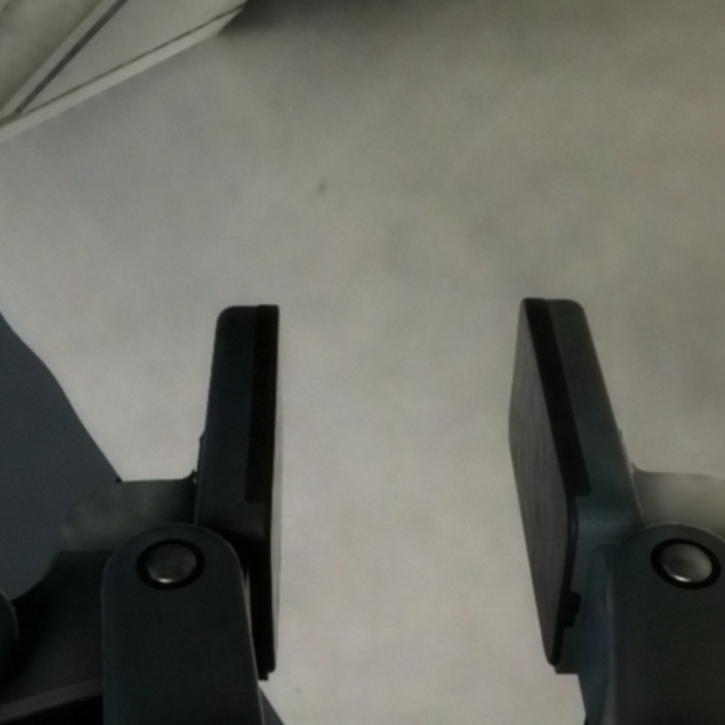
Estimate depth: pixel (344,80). The depth is 36 cm.
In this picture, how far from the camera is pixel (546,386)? About 13 cm.
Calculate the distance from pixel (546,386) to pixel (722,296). Looks like 22 cm.
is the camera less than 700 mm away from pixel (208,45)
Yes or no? yes
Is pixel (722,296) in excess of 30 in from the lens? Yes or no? no
